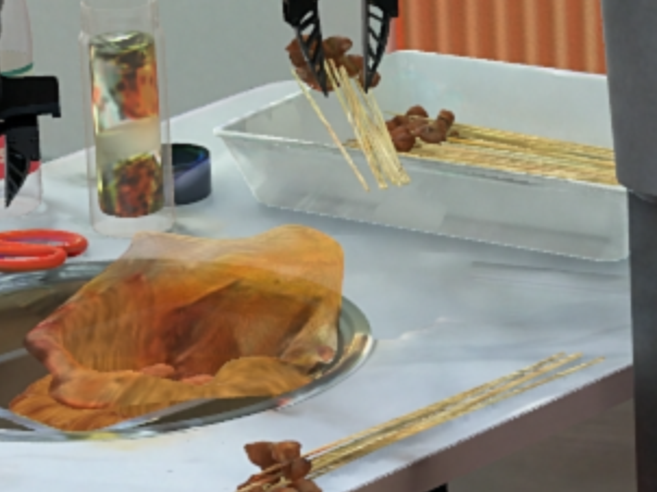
The 3D distance between the clear cylindrical container at (116,40) and point (199,382) comes to 0.34 m.
Measured from the camera, point (625,229) is 4.10 m away.
A straight line from the orange stained plastic bag at (286,308) to point (484,99) would be 0.48 m long.
Relative to the camera, point (594,149) sits at a depth of 4.30 m.
The clear cylindrical container at (116,40) is at a depth of 4.18 m.
Looking at point (653,162) and point (484,99), what sits nearer the lens is point (653,162).
